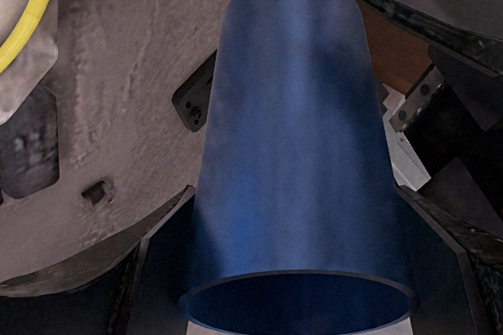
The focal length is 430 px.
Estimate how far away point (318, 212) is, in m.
0.10
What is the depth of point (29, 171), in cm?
28.2
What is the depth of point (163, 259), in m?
0.11
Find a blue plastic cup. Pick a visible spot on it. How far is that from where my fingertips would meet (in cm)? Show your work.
Where the fingertips would meet: at (294, 183), depth ≈ 14.6 cm
Blue plastic cup: at (274, 192), depth ≈ 10.7 cm
Forward = object depth - fingertip depth = 10.7 - 14.6 = -3.9 cm
Right of the fingertips ≈ -0.6 cm
Down from the fingertips ≈ 0.0 cm
Straight-line distance = sqrt(forward^2 + right^2 + down^2) = sqrt((-3.9)^2 + (-0.6)^2 + 0.0^2) = 3.9 cm
